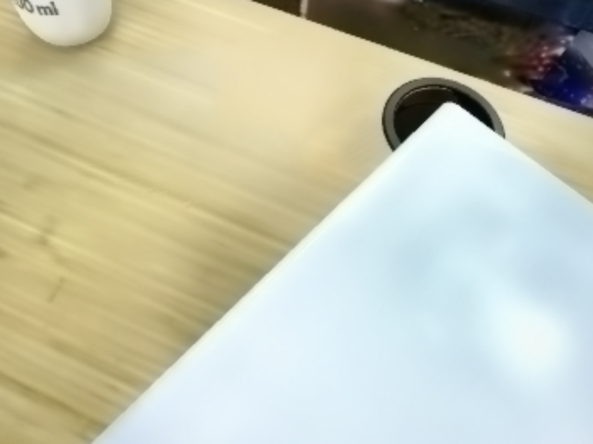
**Question:** How much farther off is the spot at pixel <12, 346> than the spot at pixel <223, 411>?
**Answer:** 15.7 cm

**Question:** Next: depth of the spot at pixel <129, 387> minus depth of the spot at pixel <585, 225>.
**Answer:** 12.7 cm

**Question:** Distance of the spot at pixel <347, 7> from the lens?
**Answer:** 69.7 cm

**Question:** Is the spot at pixel <168, 360> further back in the scene than the spot at pixel <558, 274>?
**Answer:** yes

**Question:** For the log: distance between the spot at pixel <12, 346> and the spot at pixel <347, 7>?
**Answer:** 61.2 cm

